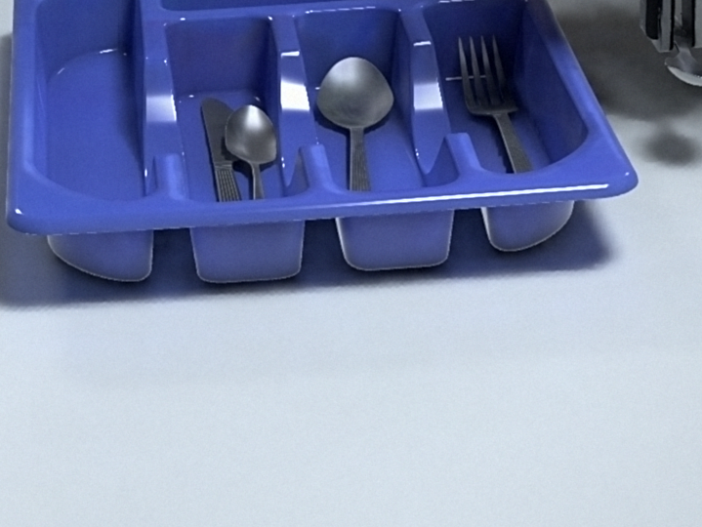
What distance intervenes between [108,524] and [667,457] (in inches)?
8.74

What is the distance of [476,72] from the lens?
52.98 inches

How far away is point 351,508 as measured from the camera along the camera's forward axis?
978 millimetres

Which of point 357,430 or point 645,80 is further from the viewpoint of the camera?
point 645,80

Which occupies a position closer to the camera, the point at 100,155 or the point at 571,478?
the point at 571,478

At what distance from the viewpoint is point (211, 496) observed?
98.8 centimetres

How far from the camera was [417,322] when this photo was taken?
1.116m

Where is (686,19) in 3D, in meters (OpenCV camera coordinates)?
(0.169, -0.123, 1.283)

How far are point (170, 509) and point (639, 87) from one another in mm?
474

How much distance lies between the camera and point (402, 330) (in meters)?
1.110

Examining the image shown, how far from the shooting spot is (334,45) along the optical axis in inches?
53.18

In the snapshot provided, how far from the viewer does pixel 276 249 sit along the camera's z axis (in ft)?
3.756

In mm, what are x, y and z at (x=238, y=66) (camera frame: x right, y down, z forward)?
(-60, -105, 1350)

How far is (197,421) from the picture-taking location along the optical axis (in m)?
1.042

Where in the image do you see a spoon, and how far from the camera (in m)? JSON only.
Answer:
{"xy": [687, 66], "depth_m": 1.261}

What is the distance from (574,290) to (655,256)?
52 mm

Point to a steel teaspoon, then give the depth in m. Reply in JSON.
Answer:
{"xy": [262, 146], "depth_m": 1.280}

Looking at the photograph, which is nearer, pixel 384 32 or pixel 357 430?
pixel 357 430

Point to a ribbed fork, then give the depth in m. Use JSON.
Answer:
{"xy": [519, 158], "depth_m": 1.250}

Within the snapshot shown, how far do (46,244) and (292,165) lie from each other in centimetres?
13.5
